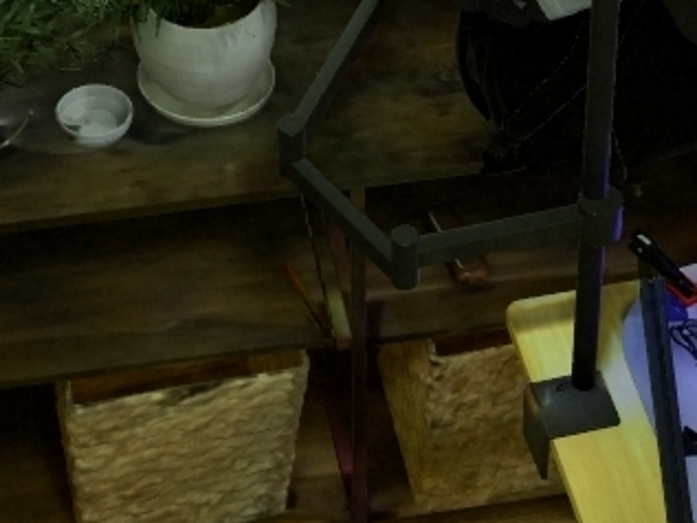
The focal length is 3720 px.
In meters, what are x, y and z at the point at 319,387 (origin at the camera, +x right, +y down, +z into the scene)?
(-0.040, 0.176, 5.162)

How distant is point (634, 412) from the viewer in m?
4.086

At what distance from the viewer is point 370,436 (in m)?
5.102

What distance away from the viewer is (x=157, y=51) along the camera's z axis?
176.34 inches

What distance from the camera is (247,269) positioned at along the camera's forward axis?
4.812 metres

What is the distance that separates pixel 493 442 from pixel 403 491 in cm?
16.4

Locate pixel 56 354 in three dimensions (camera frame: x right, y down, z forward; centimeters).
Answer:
(-36.9, 11.8, 470.8)

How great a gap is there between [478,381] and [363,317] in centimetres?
21.9

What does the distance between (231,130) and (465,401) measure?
54.5cm

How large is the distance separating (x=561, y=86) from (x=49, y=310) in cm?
77.7

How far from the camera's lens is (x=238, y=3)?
14.762 feet

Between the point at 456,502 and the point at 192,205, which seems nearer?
the point at 192,205

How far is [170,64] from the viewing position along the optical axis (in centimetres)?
447.8

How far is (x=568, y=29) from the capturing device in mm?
4404

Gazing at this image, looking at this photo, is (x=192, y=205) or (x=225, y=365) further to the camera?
(x=225, y=365)

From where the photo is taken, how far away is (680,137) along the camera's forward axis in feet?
14.757

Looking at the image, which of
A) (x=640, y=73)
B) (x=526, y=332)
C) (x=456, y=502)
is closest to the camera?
(x=526, y=332)
